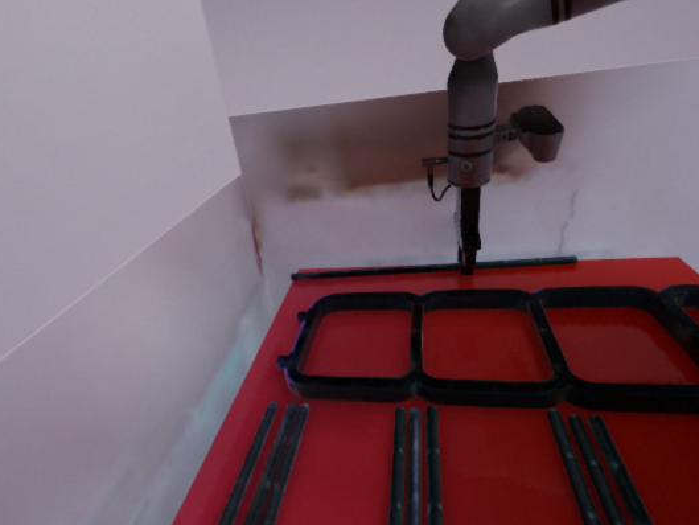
what is distance of the spot at <379, 296> to the camera
22.5 inches

Check: the spot at <488, 70> nearer than 10 inches to camera? Reply YES or NO.
NO

Please give distance of the spot at <480, 5> from the spot at <521, 113>.
7.0 inches

Estimate depth: the spot at <600, 392>.
15.3 inches

What's the depth of the spot at <480, 5> in this frame?
16.4 inches

